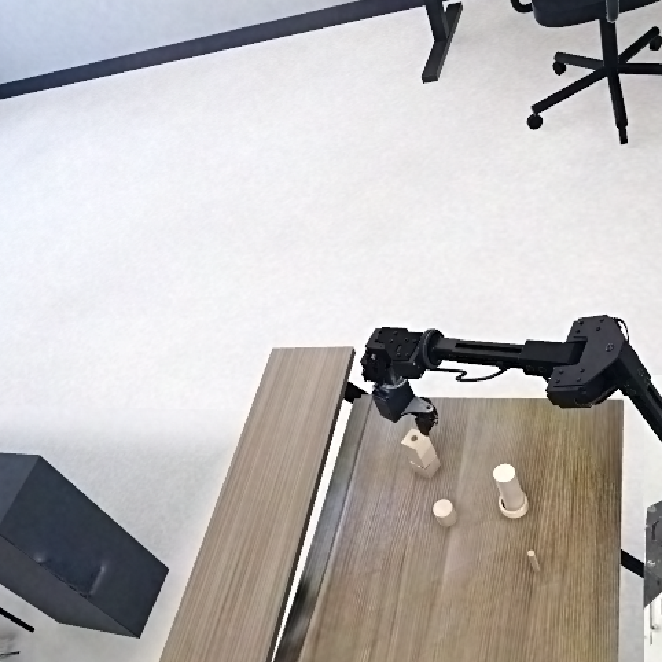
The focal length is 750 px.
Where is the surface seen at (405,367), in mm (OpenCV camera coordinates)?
(89, 44, 880)

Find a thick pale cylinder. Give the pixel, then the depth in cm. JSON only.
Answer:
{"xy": [514, 503], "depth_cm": 102.2}

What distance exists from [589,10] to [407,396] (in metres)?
1.948

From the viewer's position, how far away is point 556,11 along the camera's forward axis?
245.3 centimetres

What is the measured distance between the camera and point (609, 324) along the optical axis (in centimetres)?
75.9

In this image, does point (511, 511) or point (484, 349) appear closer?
point (484, 349)

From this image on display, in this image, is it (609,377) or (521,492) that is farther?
(521,492)

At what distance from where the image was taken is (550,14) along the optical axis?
247.3cm

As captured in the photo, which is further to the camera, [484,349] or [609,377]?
[484,349]

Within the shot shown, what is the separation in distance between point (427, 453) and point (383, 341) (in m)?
0.271

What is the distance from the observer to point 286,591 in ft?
3.089

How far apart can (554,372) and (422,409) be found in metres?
0.251

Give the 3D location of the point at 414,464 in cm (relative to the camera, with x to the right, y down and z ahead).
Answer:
(12.8, 20.6, 113.2)

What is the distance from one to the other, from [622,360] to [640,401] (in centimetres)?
7.5

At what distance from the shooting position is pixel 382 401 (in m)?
0.966

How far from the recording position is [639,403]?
76.7 cm

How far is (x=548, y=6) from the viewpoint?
2.495 m

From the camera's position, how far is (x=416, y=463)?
3.689 ft
